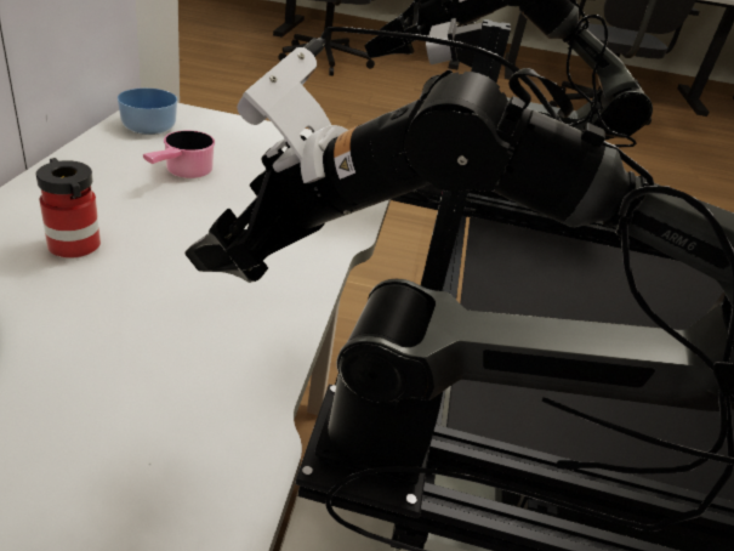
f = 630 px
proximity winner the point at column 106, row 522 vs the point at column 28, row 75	the point at column 106, row 522
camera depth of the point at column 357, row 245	97 cm
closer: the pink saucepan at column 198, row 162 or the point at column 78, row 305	the point at column 78, row 305
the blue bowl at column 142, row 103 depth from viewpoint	124 cm
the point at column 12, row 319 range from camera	73 cm
